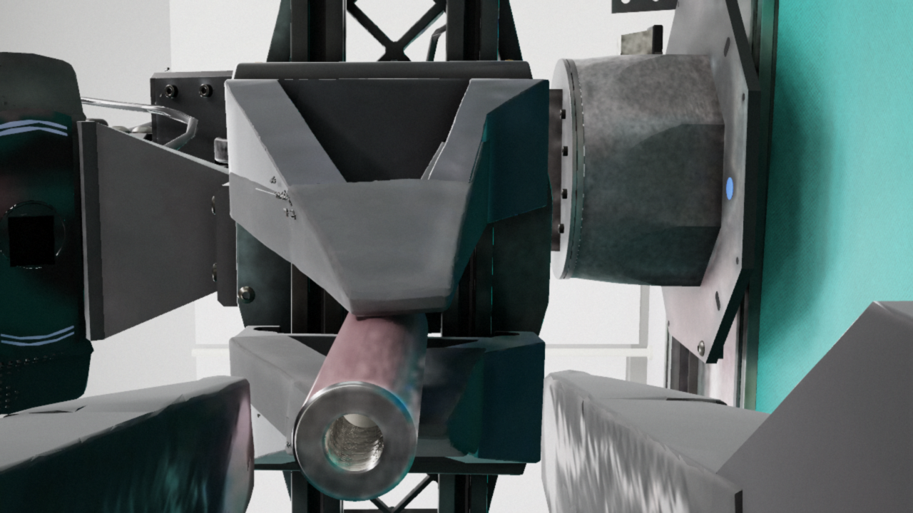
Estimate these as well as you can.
The lateral shift required before the jaws line up with the spot at (270, 274) is 1.4 inches to the left.
The horizontal and vertical correction to target the spot at (574, 109) is 2.6 inches to the right and 1.3 inches up.
Lining the jaws up with the spot at (389, 349) requires a translation of 0.1 inches to the left and 0.4 inches up.
Along where the gripper points, the separation between its tips and the spot at (270, 274) is 5.1 inches.
